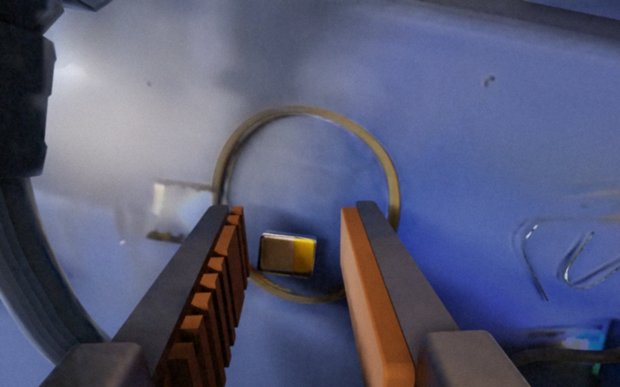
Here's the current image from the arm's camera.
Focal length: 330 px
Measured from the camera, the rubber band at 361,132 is 3.1 inches away.
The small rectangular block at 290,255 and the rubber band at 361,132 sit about 1.3 inches from each other.
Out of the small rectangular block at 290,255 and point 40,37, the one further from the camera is the small rectangular block at 290,255.
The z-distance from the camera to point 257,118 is 3.1 inches.
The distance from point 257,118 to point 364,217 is 1.4 inches.
